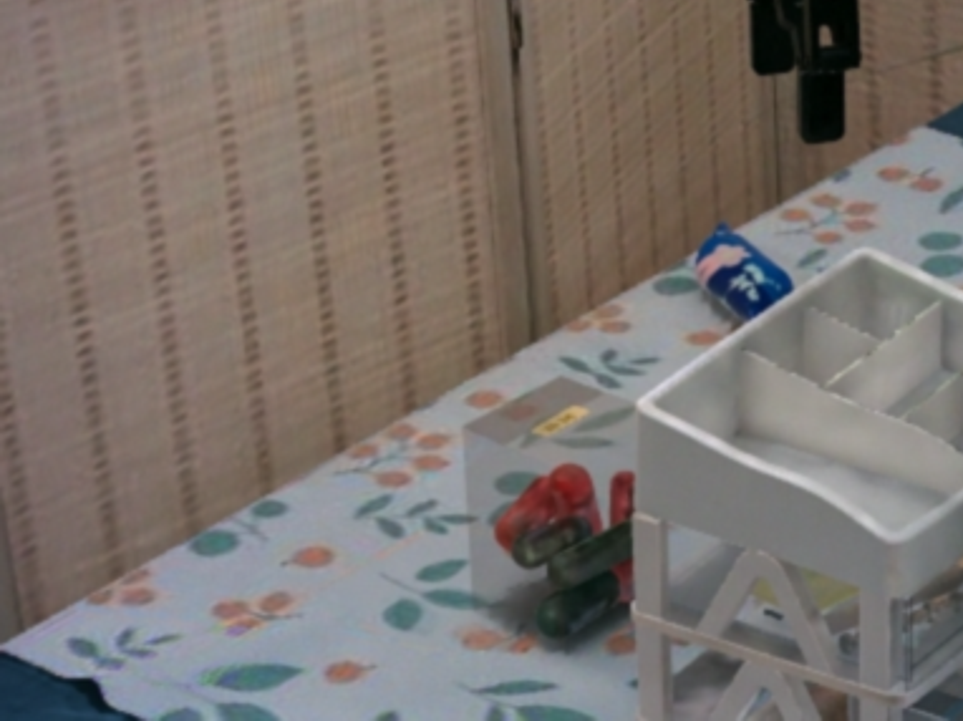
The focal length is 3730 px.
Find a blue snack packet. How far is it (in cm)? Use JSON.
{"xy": [714, 260], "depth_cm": 243.2}
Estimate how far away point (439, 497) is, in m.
2.226
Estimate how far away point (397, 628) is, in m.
2.092
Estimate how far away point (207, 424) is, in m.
2.487
